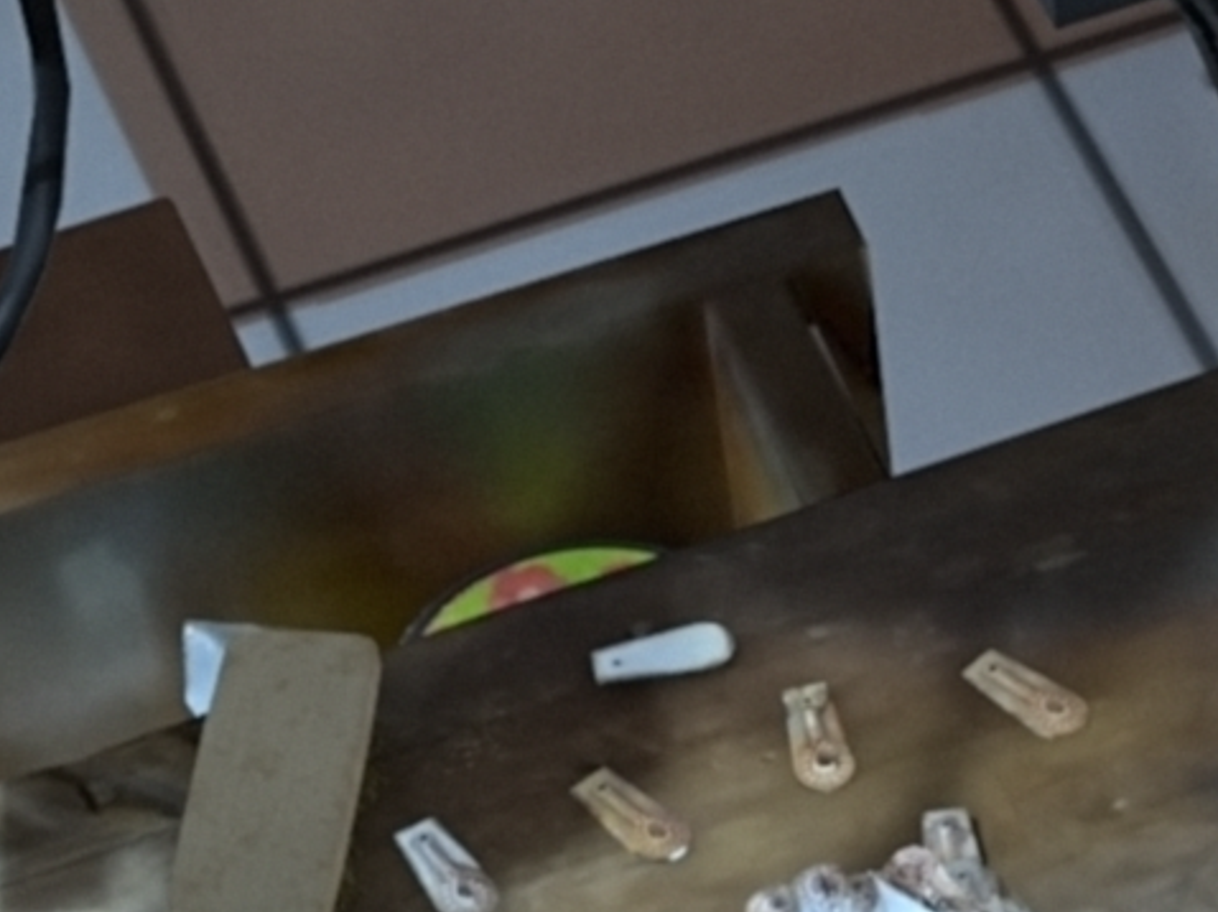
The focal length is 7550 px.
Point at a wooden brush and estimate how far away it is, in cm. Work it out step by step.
Location: (291, 869)
Edges: (191, 788), (353, 824)
Size in the image = √((353 - 191)² + (824 - 788)²) = 166 px
Physical size ≈ 3.2 cm
Depth = focal length × physical size / size in the image = 7550 × 3.2 / 166 = 145.5 cm
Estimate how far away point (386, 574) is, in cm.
167.1
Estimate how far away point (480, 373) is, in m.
1.637
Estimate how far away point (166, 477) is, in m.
1.625
